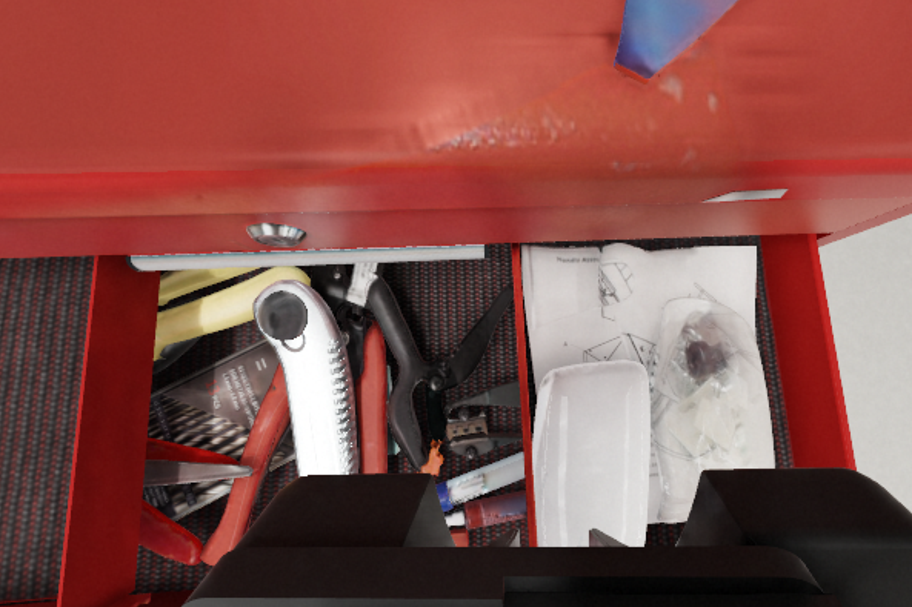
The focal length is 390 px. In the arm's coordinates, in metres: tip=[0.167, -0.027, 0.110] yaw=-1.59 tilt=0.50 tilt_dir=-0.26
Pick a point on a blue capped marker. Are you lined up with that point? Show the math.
Blue capped marker: at (506, 475)
Where the gripper would land: (537, 494)
Offset right in the image ≈ -0.013 m
Offset up in the image ≈ -0.003 m
Image right, in the arm's axes = (cos(yaw), sin(yaw)) = (cos(-1.59), sin(-1.59)) = (-0.019, -1.000)
Image up, in the arm's axes = (-sin(yaw), cos(yaw)) = (1.000, -0.019)
Move = offset right · image right + offset up · image up = -0.013 · (-0.019, -1.000) + (-0.003) · (1.000, -0.019) = (-0.003, 0.013) m
Goal = tip + move = (0.167, -0.027) + (-0.003, 0.013) = (0.164, -0.014) m
Distance to move = √((-0.003)² + 0.013²) = 0.013 m
Lined up (within 0.02 m)? 0.013 < 0.02, so yes
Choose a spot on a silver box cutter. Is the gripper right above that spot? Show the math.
Silver box cutter: at (316, 351)
Where the gripper would land: (537, 494)
Offset right in the image ≈ -0.120 m
Offset up in the image ≈ 0.076 m
Image right, in the arm's axes = (cos(yaw), sin(yaw)) = (cos(-1.59), sin(-1.59)) = (-0.019, -1.000)
Image up, in the arm's axes = (-sin(yaw), cos(yaw)) = (1.000, -0.019)
Move = offset right · image right + offset up · image up = -0.120 · (-0.019, -1.000) + 0.076 · (1.000, -0.019) = (0.078, 0.119) m
Goal = tip + move = (0.167, -0.027) + (0.078, 0.119) = (0.245, 0.092) m
Distance to move = √(0.078² + 0.119²) = 0.142 m
Lined up (within 0.02 m)? 0.142 ≥ 0.02, so no
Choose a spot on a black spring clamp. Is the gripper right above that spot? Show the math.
Black spring clamp: at (389, 314)
Where the gripper would land: (537, 494)
Offset right in the image ≈ -0.083 m
Offset up in the image ≈ 0.097 m
Image right, in the arm's axes = (cos(yaw), sin(yaw)) = (cos(-1.59), sin(-1.59)) = (-0.019, -1.000)
Image up, in the arm's axes = (-sin(yaw), cos(yaw)) = (1.000, -0.019)
Move = offset right · image right + offset up · image up = -0.083 · (-0.019, -1.000) + 0.097 · (1.000, -0.019) = (0.099, 0.081) m
Goal = tip + move = (0.167, -0.027) + (0.099, 0.081) = (0.266, 0.054) m
Distance to move = √(0.099² + 0.081²) = 0.128 m
Lined up (within 0.02 m)? 0.128 ≥ 0.02, so no
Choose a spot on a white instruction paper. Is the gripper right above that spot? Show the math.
White instruction paper: at (588, 309)
Where the gripper would land: (537, 494)
Offset right in the image ≈ 0.035 m
Offset up in the image ≈ 0.094 m
Image right, in the arm's axes = (cos(yaw), sin(yaw)) = (cos(-1.59), sin(-1.59)) = (-0.019, -1.000)
Image up, in the arm's axes = (-sin(yaw), cos(yaw)) = (1.000, -0.019)
Move = offset right · image right + offset up · image up = 0.035 · (-0.019, -1.000) + 0.094 · (1.000, -0.019) = (0.093, -0.037) m
Goal = tip + move = (0.167, -0.027) + (0.093, -0.037) = (0.260, -0.064) m
Distance to move = √(0.093² + (-0.037)²) = 0.100 m
Lined up (within 0.02 m)? 0.100 ≥ 0.02, so no
